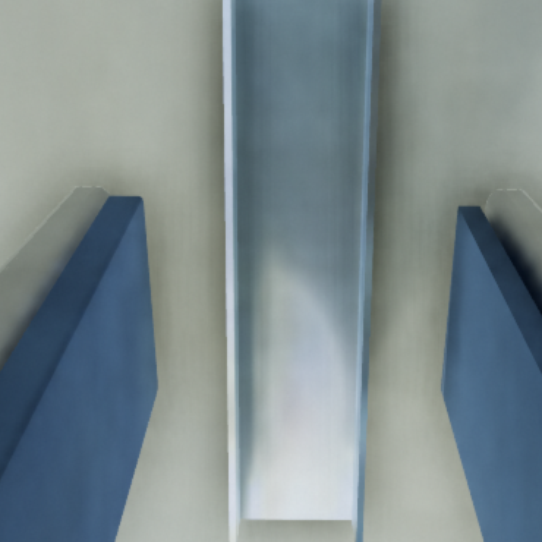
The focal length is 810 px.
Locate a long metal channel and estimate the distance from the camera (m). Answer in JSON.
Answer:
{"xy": [290, 69], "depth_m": 0.071}

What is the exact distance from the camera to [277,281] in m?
0.076

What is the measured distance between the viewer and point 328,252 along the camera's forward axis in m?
0.075

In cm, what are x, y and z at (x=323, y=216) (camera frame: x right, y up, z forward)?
(0.5, 0.5, 7.4)

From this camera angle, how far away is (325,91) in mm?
71

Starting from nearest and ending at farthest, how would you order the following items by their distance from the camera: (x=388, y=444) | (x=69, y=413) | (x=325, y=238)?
(x=69, y=413)
(x=325, y=238)
(x=388, y=444)

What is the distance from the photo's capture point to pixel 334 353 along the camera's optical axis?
0.078 metres

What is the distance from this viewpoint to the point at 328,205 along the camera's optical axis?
0.243 feet

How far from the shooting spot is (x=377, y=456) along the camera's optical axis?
9.6 centimetres

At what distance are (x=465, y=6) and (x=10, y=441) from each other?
0.207 ft

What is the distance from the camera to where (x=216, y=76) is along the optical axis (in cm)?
8.5

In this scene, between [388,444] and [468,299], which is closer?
[468,299]

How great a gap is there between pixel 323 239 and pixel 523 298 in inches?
0.88

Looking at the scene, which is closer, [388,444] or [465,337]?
[465,337]

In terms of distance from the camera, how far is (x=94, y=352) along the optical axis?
58 mm

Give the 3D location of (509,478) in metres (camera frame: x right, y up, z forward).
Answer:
(0.017, -0.014, 0.056)

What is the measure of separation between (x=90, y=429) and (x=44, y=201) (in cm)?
3.9

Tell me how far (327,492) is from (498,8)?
52 mm
